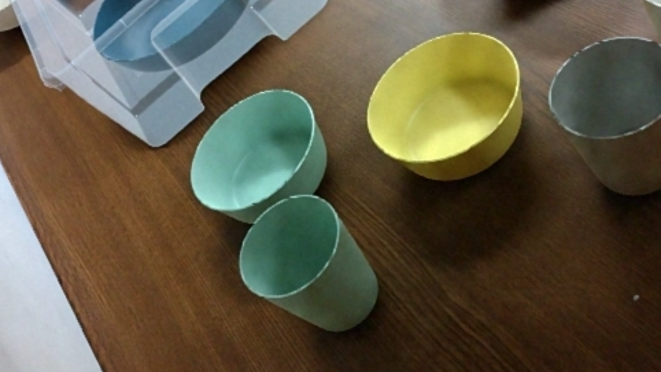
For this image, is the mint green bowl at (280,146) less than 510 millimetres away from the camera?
Nope.
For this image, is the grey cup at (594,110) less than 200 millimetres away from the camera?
Nope.
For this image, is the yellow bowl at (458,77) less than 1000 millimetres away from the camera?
Yep.
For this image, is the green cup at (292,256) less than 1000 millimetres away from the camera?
Yep.
